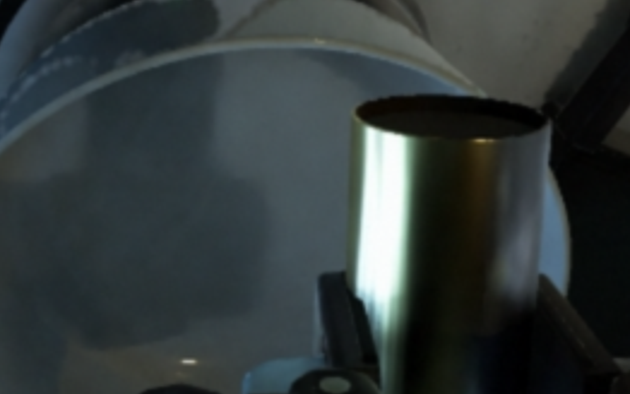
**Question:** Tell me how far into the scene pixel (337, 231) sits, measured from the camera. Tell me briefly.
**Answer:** From the viewpoint of this photo, pixel (337, 231) is 33.3 cm away.

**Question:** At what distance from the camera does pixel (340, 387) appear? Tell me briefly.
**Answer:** Pixel (340, 387) appears at a camera distance of 12.3 cm.

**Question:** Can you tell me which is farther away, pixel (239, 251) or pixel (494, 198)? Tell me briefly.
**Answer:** Ranking pixel (239, 251) and pixel (494, 198) by depth, the farther comes out as pixel (239, 251).

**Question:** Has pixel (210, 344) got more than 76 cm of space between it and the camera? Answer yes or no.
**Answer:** no

